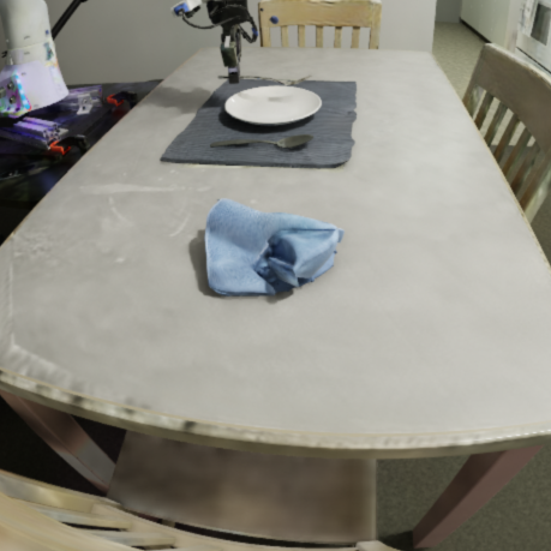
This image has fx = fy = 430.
Q: Looking at this photo, what's the depth of the white plate at [270, 109]?
[A] 18.6 centimetres
[B] 39.1 centimetres
[C] 82.2 centimetres
A: [C]
Q: Looking at this photo, what's the depth of the blue cloth at [238, 240]?
[A] 70.9 centimetres
[B] 50.6 centimetres
A: [B]
Q: Looking at this photo, what's the depth of the point at [514, 270]?
[A] 115.4 centimetres
[B] 47.6 centimetres
[C] 30.6 centimetres
[D] 74.1 centimetres
A: [B]
Q: Looking at this photo, what's the depth of the point at [201, 258]?
[A] 53.7 centimetres
[B] 25.9 centimetres
A: [A]
Q: Looking at this photo, what's the depth of the point at [173, 21]?
[A] 128.9 centimetres
[B] 84.8 centimetres
[C] 297.6 centimetres
[D] 195.8 centimetres
A: [D]
